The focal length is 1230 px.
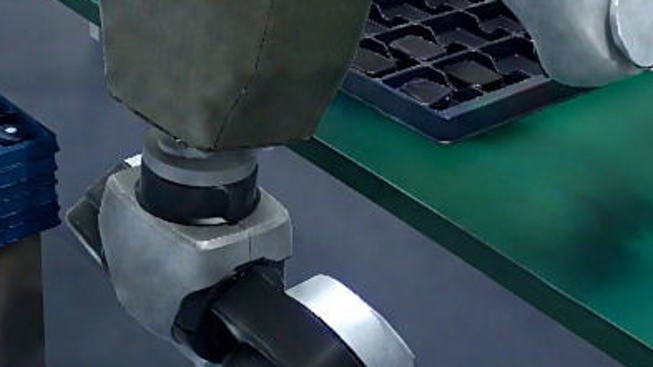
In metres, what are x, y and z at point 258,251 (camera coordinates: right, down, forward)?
(-0.050, 0.050, 0.905)

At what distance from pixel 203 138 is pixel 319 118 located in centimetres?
9.7

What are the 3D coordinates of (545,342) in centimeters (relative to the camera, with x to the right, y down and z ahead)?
(35.9, 26.1, 202.4)

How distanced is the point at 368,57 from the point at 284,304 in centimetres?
29.0

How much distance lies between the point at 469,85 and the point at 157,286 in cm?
33.2

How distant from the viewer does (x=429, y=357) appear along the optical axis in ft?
6.443

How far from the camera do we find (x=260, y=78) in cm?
78.9

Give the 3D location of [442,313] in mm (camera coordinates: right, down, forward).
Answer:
(196, 218, 2072)

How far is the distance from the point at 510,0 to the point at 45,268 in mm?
1473

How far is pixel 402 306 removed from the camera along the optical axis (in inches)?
81.87

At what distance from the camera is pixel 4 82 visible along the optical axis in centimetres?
268.9

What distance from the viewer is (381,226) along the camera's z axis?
2294 millimetres

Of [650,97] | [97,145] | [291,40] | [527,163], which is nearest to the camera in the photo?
[291,40]

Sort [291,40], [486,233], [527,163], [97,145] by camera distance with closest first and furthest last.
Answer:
[291,40], [486,233], [527,163], [97,145]

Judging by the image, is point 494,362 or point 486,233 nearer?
point 486,233

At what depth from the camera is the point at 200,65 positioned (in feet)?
2.619

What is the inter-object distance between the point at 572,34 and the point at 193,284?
0.320m

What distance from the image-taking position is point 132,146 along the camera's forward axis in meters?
2.482

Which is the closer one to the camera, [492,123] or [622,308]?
[622,308]

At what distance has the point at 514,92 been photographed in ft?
3.377

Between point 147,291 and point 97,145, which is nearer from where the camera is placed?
point 147,291

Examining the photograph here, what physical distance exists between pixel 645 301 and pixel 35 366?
0.881 meters

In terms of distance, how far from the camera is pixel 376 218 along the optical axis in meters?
2.319
